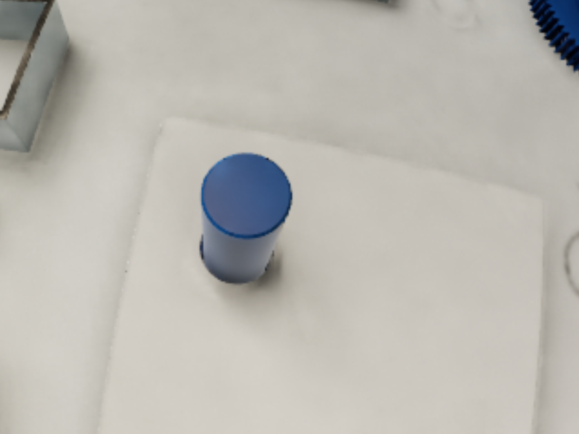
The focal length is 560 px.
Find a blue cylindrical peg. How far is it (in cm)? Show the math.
Position in the image: (240, 209)
Opposite edges: (201, 217), (286, 217)
Size in the image = 286 - 201 = 85 px
Physical size: about 1.5 cm
Distance from the camera = focal length * physical size / size in the image = 560 * 1.5 / 85 = 9.9 cm
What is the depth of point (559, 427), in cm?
15.3
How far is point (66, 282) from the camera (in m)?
0.134
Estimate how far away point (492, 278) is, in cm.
14.1
